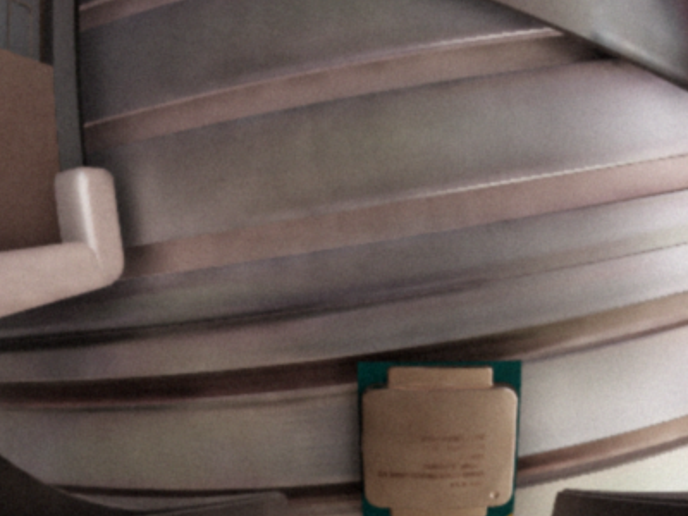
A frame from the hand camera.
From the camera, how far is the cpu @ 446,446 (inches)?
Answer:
5.7 in.
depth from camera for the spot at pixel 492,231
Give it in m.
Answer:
0.142 m.
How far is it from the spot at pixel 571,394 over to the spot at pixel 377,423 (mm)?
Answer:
56 mm.
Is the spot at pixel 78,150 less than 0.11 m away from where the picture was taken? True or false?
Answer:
False.
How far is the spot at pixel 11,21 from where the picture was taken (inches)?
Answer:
4.7 in.
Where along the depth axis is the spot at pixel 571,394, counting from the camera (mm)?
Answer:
144 mm.
